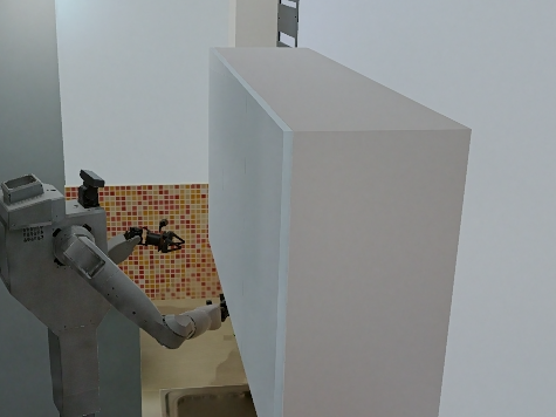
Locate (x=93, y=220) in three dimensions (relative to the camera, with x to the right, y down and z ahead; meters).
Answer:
(-0.706, 0.047, 2.817)

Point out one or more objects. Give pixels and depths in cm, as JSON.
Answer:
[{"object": "white cabinet", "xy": [386, 385], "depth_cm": 150.8}]

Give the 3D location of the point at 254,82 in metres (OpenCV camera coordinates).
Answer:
(-0.057, -0.308, 1.824)

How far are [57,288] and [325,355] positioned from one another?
1651 mm

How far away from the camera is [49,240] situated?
2748mm

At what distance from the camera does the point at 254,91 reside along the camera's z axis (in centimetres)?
169.2

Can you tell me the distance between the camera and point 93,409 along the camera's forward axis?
306.6 cm

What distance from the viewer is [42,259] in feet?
9.035

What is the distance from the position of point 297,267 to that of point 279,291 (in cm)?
5.8

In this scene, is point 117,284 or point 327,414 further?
point 117,284

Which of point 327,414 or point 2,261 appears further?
point 2,261

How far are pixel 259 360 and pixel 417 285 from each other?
41.2 centimetres

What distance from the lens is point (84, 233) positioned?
9.073ft

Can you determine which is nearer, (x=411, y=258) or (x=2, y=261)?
(x=411, y=258)

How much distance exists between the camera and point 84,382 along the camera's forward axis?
299.8 cm

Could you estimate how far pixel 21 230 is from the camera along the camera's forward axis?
8.790 feet

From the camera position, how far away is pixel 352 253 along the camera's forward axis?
1401 millimetres

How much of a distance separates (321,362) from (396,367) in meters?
0.156
